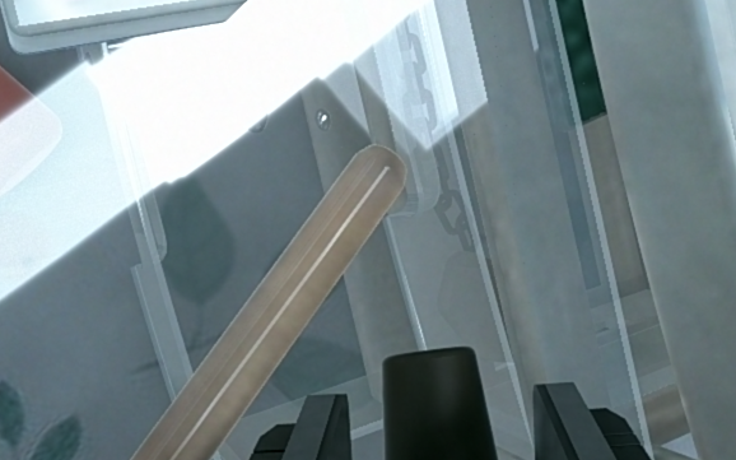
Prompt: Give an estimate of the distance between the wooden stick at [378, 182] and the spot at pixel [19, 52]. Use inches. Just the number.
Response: 2.9

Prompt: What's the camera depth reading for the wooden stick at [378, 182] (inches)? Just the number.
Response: 7.2

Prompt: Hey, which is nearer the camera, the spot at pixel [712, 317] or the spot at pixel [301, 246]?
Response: spot at pixel [712, 317]

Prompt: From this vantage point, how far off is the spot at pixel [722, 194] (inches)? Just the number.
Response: 5.0

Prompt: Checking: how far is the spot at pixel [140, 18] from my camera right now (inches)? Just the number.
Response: 6.3

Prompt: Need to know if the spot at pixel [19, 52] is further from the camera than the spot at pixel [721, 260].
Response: yes

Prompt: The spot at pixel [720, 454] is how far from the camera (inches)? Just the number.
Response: 5.9

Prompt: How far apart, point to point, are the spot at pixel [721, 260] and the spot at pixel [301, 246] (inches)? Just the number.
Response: 3.3

